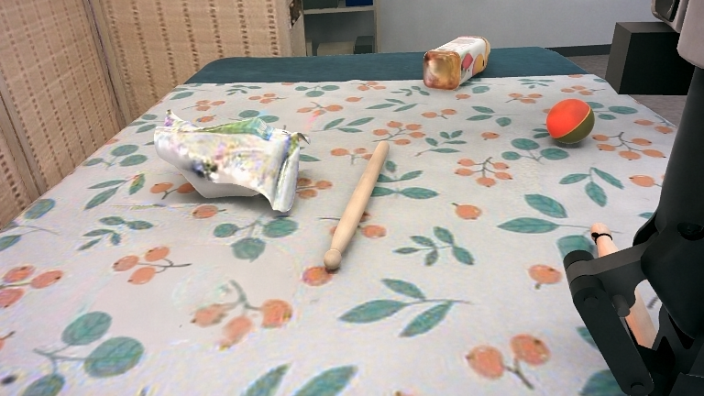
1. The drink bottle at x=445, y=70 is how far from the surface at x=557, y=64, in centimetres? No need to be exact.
26 cm
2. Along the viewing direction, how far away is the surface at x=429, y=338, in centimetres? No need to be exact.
31 cm
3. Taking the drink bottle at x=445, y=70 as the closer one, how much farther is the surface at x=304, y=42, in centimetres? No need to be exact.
32 cm
